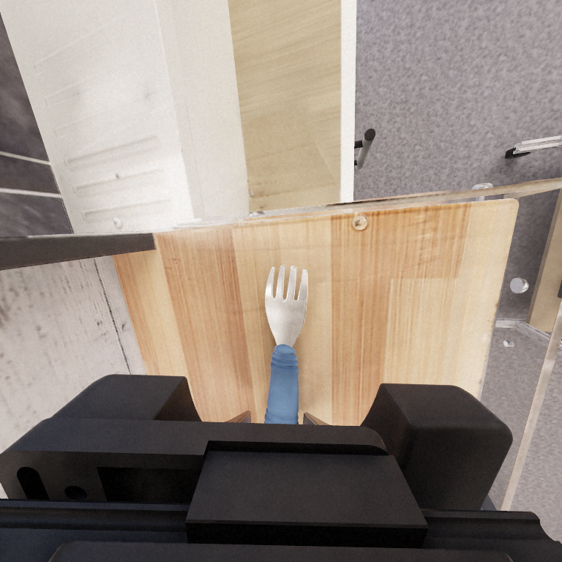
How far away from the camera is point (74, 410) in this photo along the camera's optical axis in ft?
0.12

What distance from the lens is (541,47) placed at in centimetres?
44.7

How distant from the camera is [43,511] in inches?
1.09

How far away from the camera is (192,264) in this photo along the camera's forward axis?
138 mm

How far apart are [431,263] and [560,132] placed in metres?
0.79

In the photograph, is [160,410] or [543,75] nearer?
[160,410]

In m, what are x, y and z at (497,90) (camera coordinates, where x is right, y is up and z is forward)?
(0.534, 0.469, 0.482)

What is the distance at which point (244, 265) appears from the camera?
0.416ft

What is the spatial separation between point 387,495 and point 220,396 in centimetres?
16.8

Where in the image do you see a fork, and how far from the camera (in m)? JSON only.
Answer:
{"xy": [289, 329], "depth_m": 0.121}

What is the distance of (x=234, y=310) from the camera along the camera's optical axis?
5.45 inches

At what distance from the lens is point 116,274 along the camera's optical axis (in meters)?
0.16

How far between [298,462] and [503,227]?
12.3cm

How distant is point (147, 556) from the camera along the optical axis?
20 mm

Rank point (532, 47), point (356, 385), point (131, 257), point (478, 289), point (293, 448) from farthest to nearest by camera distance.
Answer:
1. point (532, 47)
2. point (131, 257)
3. point (356, 385)
4. point (478, 289)
5. point (293, 448)

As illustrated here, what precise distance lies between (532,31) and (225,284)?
0.89 metres

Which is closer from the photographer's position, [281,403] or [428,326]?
[428,326]

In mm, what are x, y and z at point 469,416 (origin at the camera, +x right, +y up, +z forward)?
(36, -26, 37)
